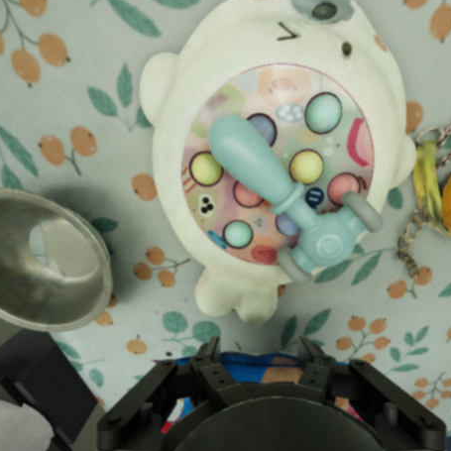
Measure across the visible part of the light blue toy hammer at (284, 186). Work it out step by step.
Physical span: about 11.6 cm
Opposite edges: (226, 115), (344, 258)
Span in pixels = sqrt((344 - 226)^2 + (258 - 115)^2) = 185 px
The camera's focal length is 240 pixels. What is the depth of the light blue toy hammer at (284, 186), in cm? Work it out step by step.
Distance from the camera = focal length * physical span / span in pixels = 240 * 11.6 / 185 = 15.0 cm
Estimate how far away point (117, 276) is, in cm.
26.0
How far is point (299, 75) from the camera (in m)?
0.153
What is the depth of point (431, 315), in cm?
28.3
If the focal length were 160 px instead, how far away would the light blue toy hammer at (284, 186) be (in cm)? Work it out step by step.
Distance from the camera = focal length * physical span / span in pixels = 160 * 11.6 / 185 = 10.0 cm
